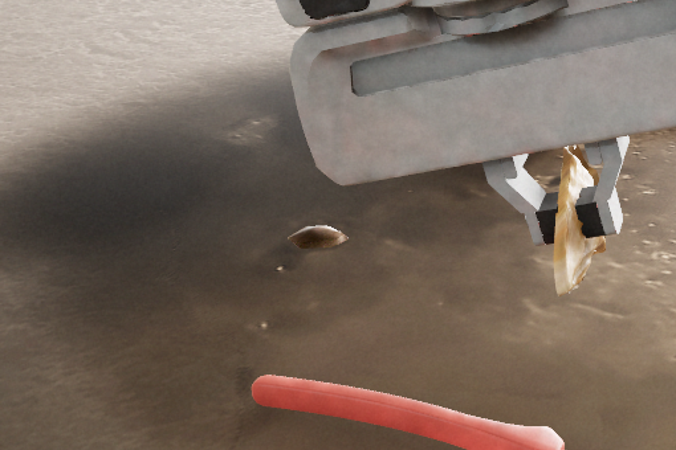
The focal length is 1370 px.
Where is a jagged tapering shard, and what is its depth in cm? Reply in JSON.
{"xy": [569, 278], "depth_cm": 56.0}
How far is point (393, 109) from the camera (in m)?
0.569
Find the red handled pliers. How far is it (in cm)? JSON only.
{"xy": [312, 401], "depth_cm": 56.8}
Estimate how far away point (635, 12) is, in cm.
52.5
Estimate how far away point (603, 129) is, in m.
0.547
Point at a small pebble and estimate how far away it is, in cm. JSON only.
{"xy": [320, 240], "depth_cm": 70.4}
